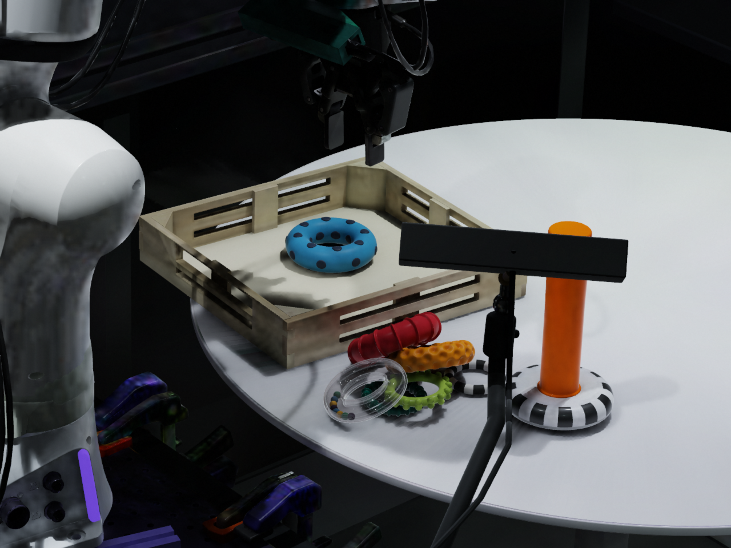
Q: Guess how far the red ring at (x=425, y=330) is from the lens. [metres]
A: 2.60
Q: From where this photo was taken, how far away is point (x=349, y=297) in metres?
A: 2.78
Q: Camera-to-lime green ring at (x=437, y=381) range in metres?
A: 2.58
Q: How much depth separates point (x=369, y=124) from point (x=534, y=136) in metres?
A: 0.48
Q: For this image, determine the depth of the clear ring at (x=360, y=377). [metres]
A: 2.58
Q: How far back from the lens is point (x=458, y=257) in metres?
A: 2.07
